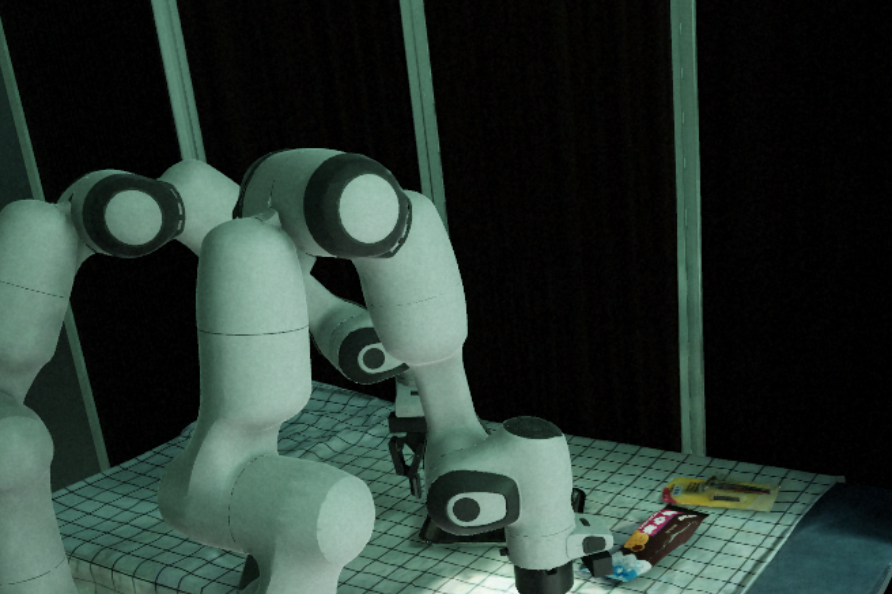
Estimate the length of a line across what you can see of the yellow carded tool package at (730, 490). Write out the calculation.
True span ≈ 18.8 cm
Endpoints: (667, 484), (777, 495)
Apparent span = √((777 - 667)² + (495 - 484)²) = 111 px
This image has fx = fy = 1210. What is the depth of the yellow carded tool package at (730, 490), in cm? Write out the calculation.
Distance = focal length · true span / apparent span = 1210 · 18.8 / 111 = 204.9 cm
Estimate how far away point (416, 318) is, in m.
1.324
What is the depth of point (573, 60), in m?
2.074
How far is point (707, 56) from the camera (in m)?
1.968
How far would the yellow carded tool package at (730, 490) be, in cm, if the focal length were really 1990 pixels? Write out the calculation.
Distance = focal length · true span / apparent span = 1990 · 18.8 / 111 = 337.0 cm
